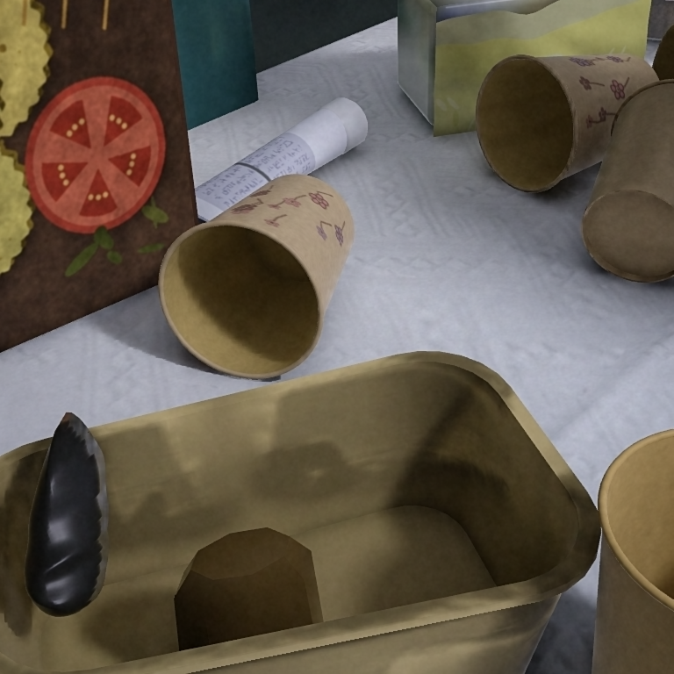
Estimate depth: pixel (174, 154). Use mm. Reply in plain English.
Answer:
Approximately 493mm.
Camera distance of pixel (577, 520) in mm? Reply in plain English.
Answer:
Approximately 303mm.
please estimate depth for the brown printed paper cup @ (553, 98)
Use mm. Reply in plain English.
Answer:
617mm from the camera.
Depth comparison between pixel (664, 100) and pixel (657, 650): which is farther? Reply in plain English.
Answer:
Pixel (664, 100) is further away.
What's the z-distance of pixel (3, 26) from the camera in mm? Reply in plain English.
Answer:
Roughly 416mm.
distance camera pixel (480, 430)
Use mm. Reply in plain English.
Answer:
363mm.
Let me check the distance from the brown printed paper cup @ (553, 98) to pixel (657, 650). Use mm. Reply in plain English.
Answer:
Close to 411mm.
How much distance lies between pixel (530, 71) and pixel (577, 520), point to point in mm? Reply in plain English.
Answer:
That's roughly 350mm.
